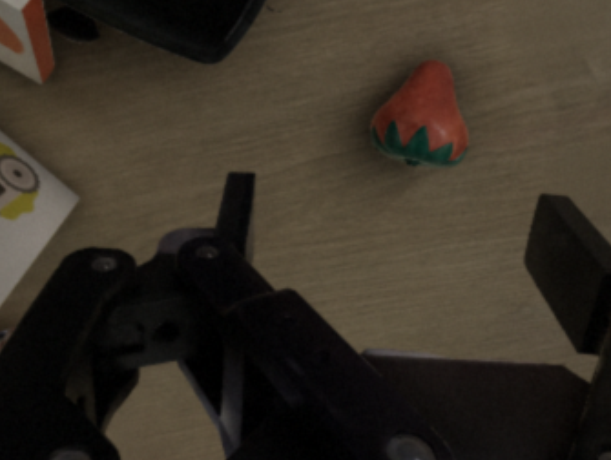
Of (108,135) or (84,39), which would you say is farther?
(108,135)

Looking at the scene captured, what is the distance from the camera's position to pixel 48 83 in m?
0.305

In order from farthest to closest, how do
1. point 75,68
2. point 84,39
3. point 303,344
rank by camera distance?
1. point 75,68
2. point 84,39
3. point 303,344

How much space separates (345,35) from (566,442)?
240 millimetres

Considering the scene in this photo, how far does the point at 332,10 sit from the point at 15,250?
0.183 meters

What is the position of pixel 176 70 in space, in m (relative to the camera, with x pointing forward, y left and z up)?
(0.303, 0.066, 0.081)

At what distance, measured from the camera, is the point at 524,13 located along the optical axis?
0.959ft

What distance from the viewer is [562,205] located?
0.158m

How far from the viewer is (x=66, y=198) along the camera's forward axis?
1.073 feet

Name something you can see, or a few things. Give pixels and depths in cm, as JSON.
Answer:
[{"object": "red strawberry toy", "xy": [403, 132], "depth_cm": 27.9}]

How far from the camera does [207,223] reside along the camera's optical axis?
34.5 centimetres

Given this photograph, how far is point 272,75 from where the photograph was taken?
0.305 m

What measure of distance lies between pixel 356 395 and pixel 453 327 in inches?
12.05

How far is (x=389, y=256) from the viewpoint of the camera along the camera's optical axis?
356 millimetres

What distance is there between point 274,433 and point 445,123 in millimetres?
214

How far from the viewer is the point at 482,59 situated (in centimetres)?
30.3

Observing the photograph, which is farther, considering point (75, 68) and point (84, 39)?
point (75, 68)

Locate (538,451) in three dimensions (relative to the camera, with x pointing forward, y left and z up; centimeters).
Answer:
(8.9, -3.0, -2.9)
